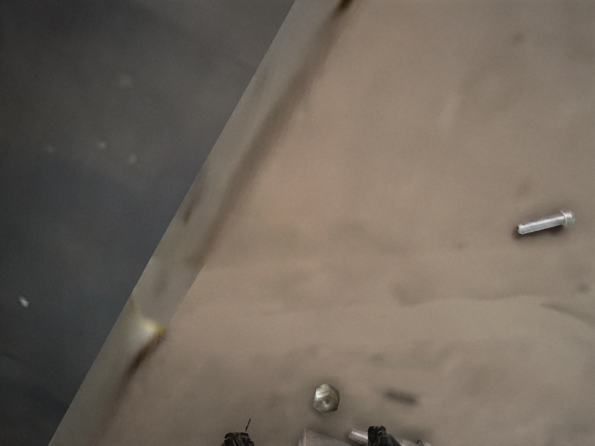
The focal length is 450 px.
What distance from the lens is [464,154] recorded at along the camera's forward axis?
0.330 feet

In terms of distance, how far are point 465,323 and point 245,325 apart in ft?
0.183

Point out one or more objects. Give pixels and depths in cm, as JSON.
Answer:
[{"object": "small screw", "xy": [565, 219], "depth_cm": 10.1}, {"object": "small nut", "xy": [326, 396], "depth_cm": 11.7}]

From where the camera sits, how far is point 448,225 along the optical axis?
0.106 m

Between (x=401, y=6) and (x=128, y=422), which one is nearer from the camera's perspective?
(x=401, y=6)

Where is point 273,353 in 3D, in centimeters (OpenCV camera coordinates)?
(-0.6, 3.4, 11.8)

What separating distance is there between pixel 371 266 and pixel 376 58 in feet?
0.156

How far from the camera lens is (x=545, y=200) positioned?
0.340 feet

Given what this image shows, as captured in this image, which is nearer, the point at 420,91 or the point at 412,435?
the point at 420,91

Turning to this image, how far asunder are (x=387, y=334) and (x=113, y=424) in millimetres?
81

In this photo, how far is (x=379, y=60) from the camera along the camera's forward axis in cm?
9.5

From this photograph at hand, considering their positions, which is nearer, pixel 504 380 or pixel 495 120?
pixel 495 120

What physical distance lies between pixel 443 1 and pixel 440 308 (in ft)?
0.230

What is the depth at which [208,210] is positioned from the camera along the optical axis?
111 millimetres

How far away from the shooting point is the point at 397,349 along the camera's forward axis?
0.117 m

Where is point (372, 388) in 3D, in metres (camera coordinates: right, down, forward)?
(0.020, 0.044, 0.121)

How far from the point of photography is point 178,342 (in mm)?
118

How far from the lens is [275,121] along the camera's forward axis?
0.335 feet
